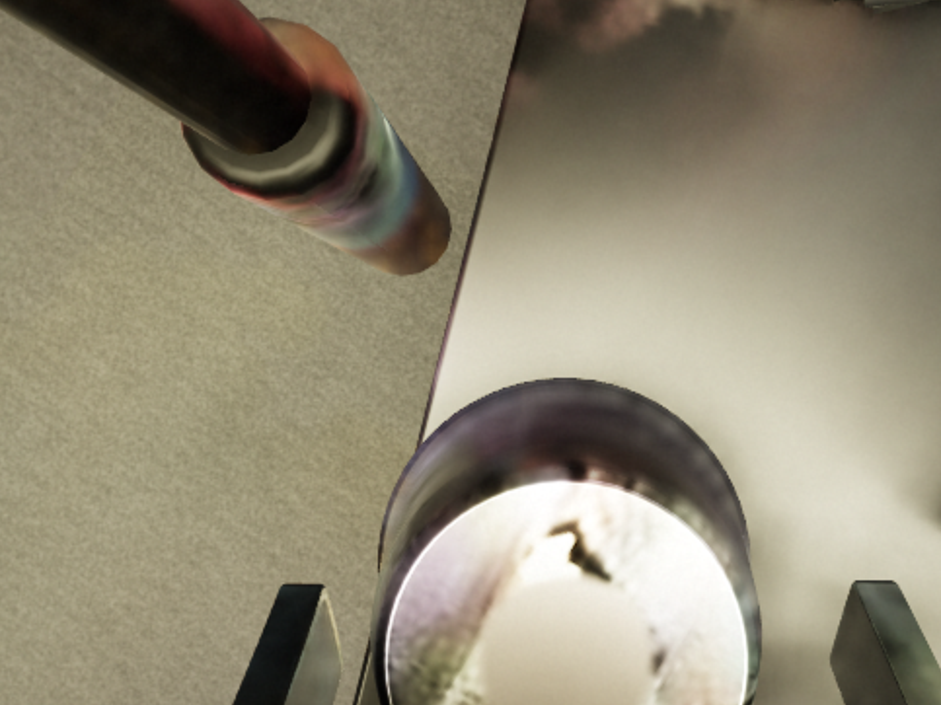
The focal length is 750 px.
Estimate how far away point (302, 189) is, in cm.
12.1
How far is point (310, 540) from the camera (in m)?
1.067
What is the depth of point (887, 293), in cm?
16.1
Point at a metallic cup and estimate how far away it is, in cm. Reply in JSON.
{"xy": [519, 554], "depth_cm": 10.9}
